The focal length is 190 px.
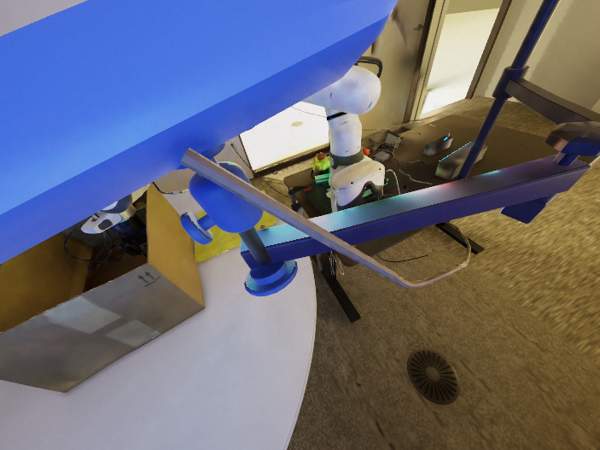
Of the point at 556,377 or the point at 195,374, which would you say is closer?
the point at 195,374

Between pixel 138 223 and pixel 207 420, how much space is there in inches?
22.79

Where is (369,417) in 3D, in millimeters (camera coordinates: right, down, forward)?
(323, 889, 887)

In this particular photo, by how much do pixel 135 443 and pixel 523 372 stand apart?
1.511 meters

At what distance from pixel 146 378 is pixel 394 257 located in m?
1.442

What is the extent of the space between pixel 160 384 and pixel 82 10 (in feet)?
2.305

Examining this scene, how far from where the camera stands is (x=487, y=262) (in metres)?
1.290

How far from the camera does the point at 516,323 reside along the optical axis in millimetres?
1041

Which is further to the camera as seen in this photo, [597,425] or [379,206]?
[597,425]

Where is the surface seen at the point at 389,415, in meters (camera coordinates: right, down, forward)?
(0.415, 0.873, 0.882)

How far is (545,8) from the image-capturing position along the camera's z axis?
336mm

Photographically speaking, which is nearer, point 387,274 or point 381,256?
point 387,274

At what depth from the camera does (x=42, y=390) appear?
0.523 meters

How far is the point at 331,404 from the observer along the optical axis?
3.079 ft

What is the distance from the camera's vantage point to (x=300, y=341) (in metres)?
0.505

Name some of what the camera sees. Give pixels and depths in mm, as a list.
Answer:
- small rectangular block (439,143): 922 mm

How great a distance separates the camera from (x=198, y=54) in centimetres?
4.4

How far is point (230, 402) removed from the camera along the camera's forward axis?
443mm
